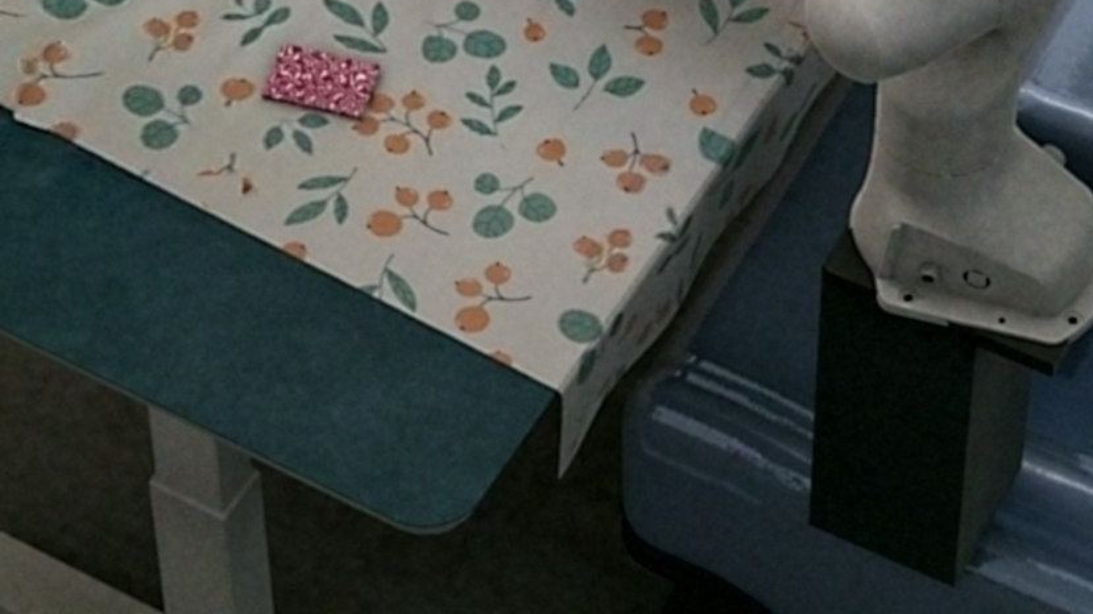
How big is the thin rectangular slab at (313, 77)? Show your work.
Actual span: about 8.6 cm
Edges: (273, 68), (371, 90)
Span in the image = sqrt((371 - 273)^2 + (90 - 68)^2) = 100 px
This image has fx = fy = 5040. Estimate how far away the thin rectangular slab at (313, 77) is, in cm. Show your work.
Distance = focal length * actual span / span in the image = 5040 * 8.6 / 100 = 433.4 cm
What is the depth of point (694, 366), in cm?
452.1
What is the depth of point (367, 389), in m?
4.016
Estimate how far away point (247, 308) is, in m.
4.066
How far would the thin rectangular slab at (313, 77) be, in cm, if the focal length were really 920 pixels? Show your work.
Distance = focal length * actual span / span in the image = 920 * 8.6 / 100 = 79.1 cm
